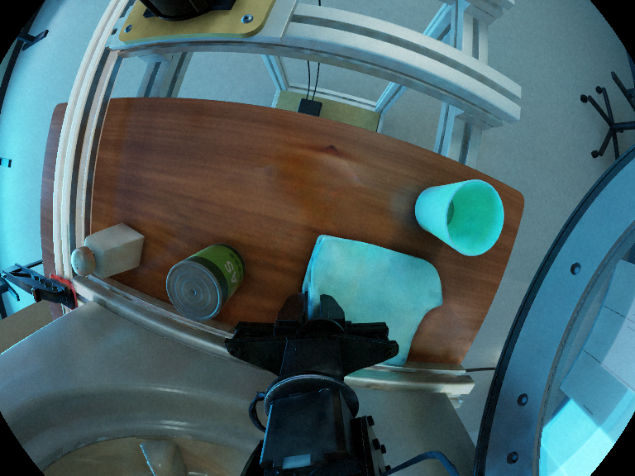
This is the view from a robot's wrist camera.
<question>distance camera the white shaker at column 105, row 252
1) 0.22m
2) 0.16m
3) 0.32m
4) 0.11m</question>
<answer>2) 0.16m</answer>
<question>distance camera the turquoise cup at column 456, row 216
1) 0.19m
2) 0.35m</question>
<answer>1) 0.19m</answer>
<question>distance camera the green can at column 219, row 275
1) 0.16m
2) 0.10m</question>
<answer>1) 0.16m</answer>
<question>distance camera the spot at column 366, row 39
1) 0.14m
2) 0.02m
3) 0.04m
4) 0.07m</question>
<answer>1) 0.14m</answer>
